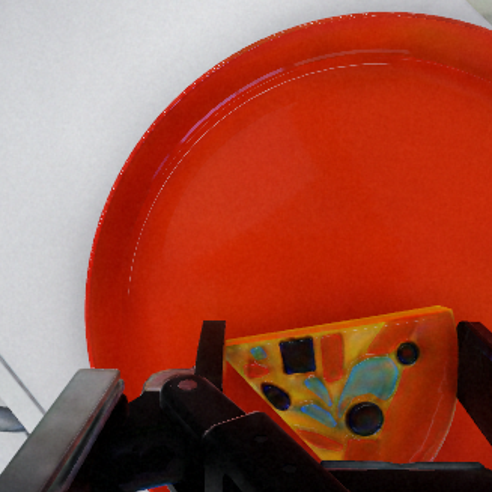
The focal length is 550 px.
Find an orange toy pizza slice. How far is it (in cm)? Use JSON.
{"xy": [381, 399], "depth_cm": 15.8}
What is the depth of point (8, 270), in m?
0.19
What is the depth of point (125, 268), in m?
0.19
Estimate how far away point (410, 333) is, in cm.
15.6
